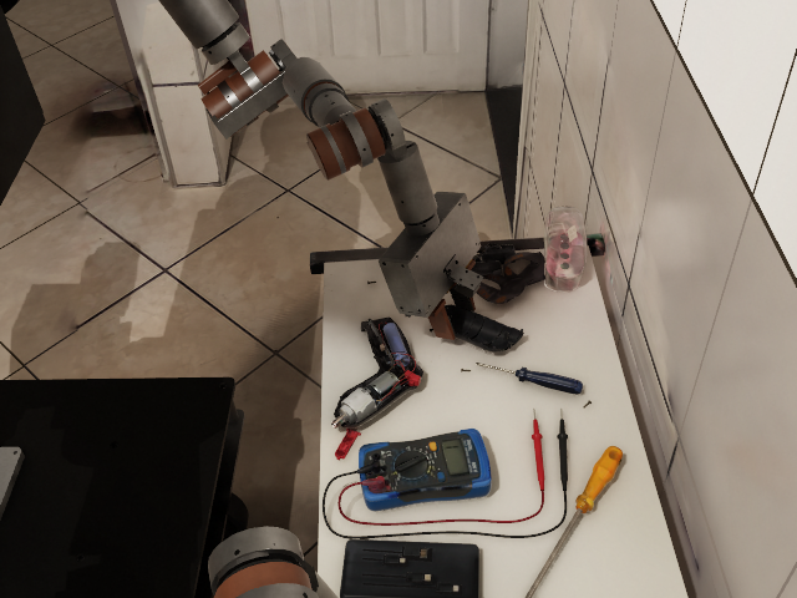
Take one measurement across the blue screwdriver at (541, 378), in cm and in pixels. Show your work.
True size ≈ 13.7 cm
Edges: (475, 362), (582, 388)
Size in pixels = √((582 - 475)² + (388 - 362)²) = 110 px
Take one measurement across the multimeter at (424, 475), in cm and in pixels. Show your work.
True size ≈ 7.2 cm
Edges: (419, 439), (428, 501)
Size in pixels = √((428 - 419)² + (501 - 439)²) = 63 px
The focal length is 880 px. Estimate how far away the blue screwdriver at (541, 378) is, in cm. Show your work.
Depth = focal length · true size / size in pixels = 880 · 13.7 / 110 = 109.6 cm
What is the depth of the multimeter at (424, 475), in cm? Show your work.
Depth = focal length · true size / size in pixels = 880 · 7.2 / 63 = 100.6 cm
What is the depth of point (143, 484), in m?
1.349
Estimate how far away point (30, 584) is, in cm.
124.1
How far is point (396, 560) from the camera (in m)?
0.924
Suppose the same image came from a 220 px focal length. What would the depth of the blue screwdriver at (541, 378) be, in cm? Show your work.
Depth = focal length · true size / size in pixels = 220 · 13.7 / 110 = 27.4 cm
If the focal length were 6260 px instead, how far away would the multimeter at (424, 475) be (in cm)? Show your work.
Depth = focal length · true size / size in pixels = 6260 · 7.2 / 63 = 715.4 cm
